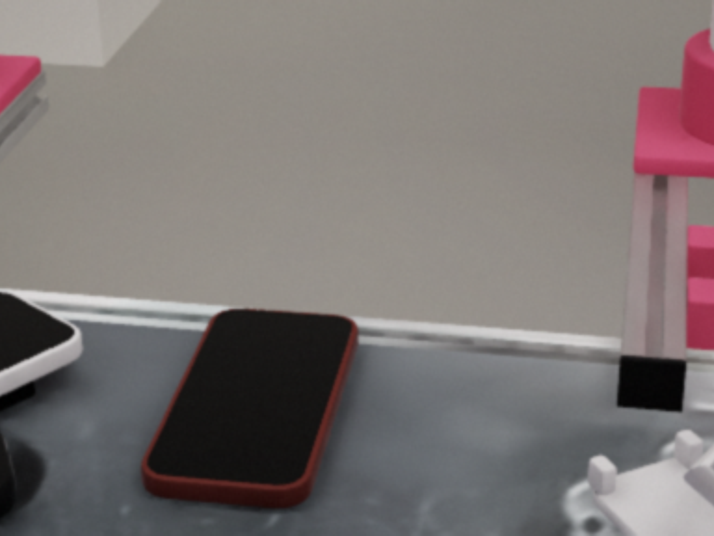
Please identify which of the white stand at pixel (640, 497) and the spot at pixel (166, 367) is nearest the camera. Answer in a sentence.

It looks like the white stand at pixel (640, 497) is nearer.

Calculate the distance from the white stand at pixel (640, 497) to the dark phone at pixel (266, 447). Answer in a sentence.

That's roughly 16.2cm.

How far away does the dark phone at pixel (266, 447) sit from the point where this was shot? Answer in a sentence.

That's 71.1cm.

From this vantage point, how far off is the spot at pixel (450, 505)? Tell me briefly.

Depth: 69.2cm.

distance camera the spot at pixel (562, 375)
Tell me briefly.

78.3cm or so.

